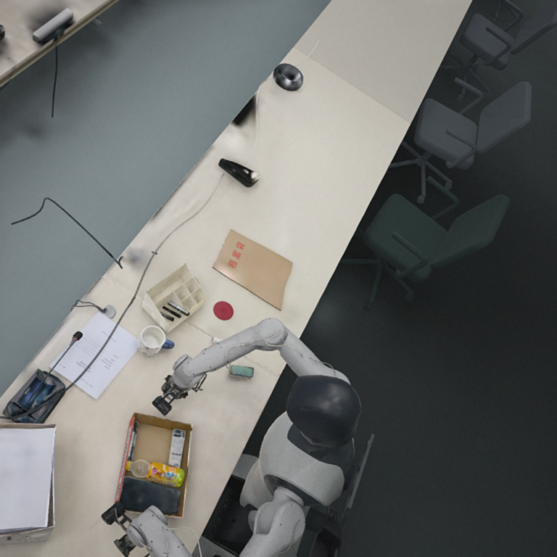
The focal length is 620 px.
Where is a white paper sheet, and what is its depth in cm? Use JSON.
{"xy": [112, 362], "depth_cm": 241.1}
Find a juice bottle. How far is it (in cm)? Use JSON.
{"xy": [144, 468], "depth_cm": 221.0}
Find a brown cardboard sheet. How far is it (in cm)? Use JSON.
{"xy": [254, 268], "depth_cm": 287.5}
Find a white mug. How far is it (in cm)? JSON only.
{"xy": [150, 341], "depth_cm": 250.9}
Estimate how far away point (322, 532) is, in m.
2.861
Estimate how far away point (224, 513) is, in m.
2.938
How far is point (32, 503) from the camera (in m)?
1.880
